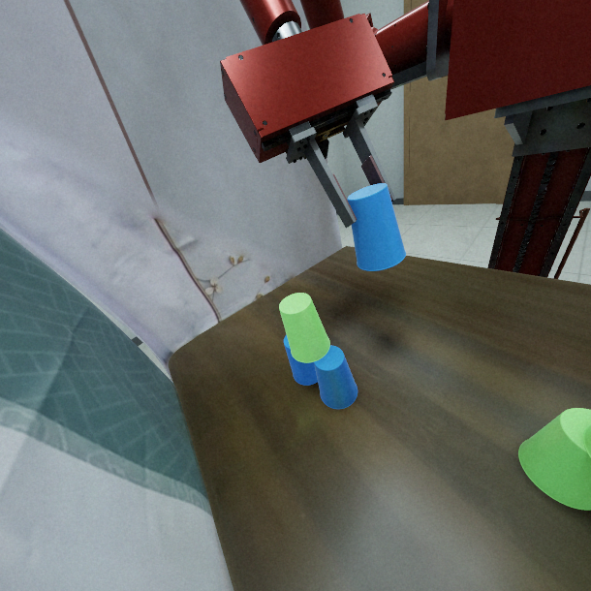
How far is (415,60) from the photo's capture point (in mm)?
447

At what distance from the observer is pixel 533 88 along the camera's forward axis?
33.0cm

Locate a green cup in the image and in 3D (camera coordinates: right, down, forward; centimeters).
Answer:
(309,344), at (2.3, 6.6, 29.3)

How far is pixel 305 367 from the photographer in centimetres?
35.6

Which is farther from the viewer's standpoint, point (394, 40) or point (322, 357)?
point (394, 40)

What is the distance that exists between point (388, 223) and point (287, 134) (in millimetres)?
136

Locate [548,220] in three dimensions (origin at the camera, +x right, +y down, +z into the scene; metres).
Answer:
(0.687, -0.196, 0.586)

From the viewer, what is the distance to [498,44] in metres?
0.331

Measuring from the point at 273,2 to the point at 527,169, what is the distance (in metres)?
0.710

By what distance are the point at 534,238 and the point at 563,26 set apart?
0.515 metres

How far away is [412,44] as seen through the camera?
42.7cm

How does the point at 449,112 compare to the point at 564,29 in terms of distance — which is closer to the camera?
the point at 564,29

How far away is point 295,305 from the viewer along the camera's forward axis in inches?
11.08

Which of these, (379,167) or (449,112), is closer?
(379,167)

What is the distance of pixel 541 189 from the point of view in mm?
546

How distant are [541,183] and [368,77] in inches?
24.26

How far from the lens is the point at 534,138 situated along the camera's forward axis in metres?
0.488

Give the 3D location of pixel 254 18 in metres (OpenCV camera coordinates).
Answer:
(-0.037, -0.274, 0.233)
